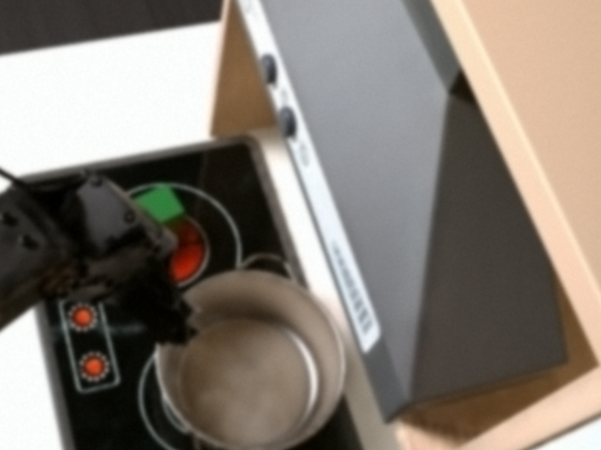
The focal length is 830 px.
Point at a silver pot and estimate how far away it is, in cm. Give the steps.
Position in the image: (276, 392)
Edges: (205, 280), (296, 444)
Apparent size = sqrt((296 - 205)^2 + (444 - 280)^2) = 188 px
True size: about 12.1 cm
Depth = focal length * true size / apparent size = 830 * 12.1 / 188 = 53.4 cm
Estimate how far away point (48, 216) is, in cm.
31.3
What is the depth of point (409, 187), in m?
0.292
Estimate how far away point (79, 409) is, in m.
0.552
